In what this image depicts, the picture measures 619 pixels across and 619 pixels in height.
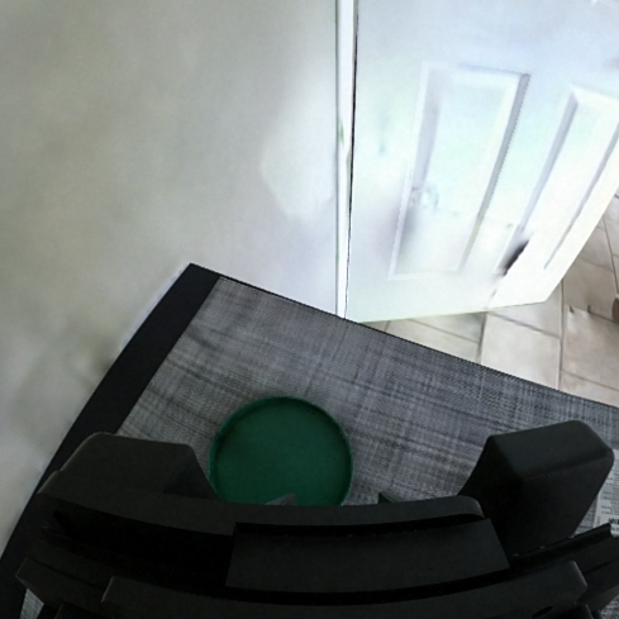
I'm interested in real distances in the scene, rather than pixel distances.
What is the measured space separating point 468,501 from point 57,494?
0.05 meters

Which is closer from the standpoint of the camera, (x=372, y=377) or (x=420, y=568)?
(x=420, y=568)

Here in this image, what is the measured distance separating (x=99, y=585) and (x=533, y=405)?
25.4 centimetres

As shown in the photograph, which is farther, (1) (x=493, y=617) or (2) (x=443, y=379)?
(2) (x=443, y=379)

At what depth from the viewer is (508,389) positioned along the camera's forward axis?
21.5 cm

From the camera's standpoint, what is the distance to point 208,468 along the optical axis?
193mm

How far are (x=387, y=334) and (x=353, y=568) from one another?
0.740 feet

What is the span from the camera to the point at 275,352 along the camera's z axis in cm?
24.3

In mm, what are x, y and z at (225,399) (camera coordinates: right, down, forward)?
(-55, 60, 226)

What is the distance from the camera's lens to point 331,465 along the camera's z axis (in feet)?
0.64

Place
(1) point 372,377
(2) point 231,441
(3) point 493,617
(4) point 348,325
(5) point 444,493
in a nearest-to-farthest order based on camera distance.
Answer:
1. (3) point 493,617
2. (5) point 444,493
3. (2) point 231,441
4. (1) point 372,377
5. (4) point 348,325

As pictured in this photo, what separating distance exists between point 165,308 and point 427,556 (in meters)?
0.28

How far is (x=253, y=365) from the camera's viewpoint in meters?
0.24

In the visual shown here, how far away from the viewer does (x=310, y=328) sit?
0.25 metres

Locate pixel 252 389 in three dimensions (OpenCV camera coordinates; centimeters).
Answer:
(-3.8, 5.3, 22.9)

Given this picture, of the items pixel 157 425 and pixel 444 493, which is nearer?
pixel 444 493

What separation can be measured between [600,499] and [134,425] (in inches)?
12.70

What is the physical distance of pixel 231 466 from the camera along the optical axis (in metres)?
0.20

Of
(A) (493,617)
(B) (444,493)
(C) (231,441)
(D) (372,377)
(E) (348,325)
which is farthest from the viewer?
(E) (348,325)

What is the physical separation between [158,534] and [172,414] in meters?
0.21

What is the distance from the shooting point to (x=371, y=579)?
28mm

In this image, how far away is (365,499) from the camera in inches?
7.29

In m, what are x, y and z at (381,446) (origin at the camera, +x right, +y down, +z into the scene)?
(0.043, 0.084, 0.203)
